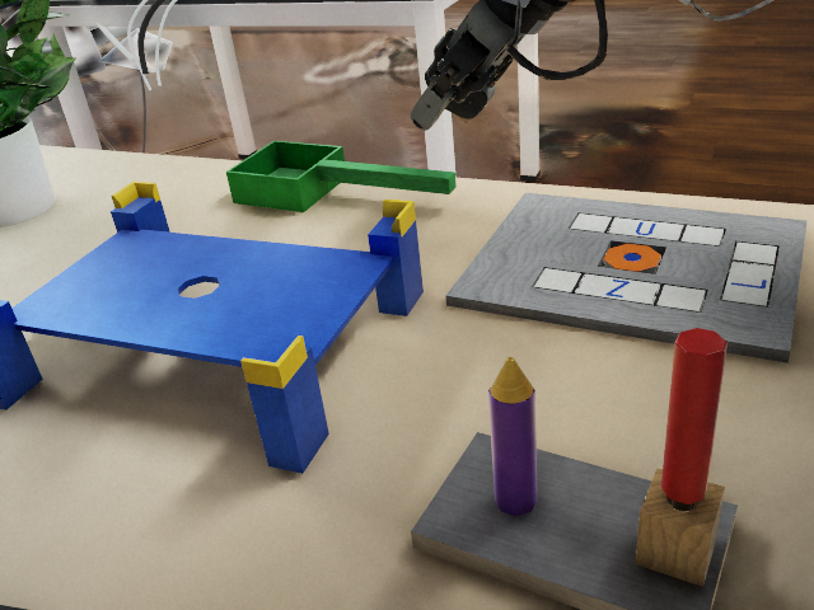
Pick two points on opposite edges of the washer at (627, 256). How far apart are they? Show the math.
True size ~ 4.0 cm
Endpoints: (606, 254), (660, 261)
Size in pixels = sqrt((660 - 606)**2 + (261 - 254)**2) = 54 px
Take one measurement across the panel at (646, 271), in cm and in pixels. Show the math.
True size ~ 23.0 cm
Endpoints: (480, 250), (797, 291)
Size in pixels = sqrt((797 - 480)**2 + (291 - 250)**2) = 320 px
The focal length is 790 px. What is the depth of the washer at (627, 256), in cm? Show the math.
Distance from the camera = focal length * true size / size in pixels = 790 * 4.0 / 54 = 58.5 cm
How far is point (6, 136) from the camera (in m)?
0.763
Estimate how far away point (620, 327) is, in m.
0.534
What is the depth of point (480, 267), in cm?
61.5
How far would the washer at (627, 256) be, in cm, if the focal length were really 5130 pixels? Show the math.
Distance from the camera = focal length * true size / size in pixels = 5130 * 4.0 / 54 = 380.0 cm
